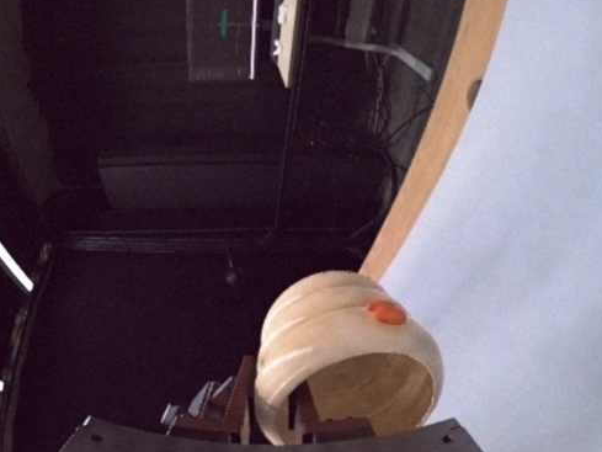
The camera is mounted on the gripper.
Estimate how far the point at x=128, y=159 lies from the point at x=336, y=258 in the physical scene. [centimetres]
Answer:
138.0 centimetres
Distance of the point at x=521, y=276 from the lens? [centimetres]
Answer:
24.4 centimetres
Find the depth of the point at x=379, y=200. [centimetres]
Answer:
185.2 centimetres
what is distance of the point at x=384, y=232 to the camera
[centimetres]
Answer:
59.2 centimetres
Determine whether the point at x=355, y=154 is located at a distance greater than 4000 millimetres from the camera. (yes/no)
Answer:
no
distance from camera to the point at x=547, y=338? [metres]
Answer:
0.200 metres
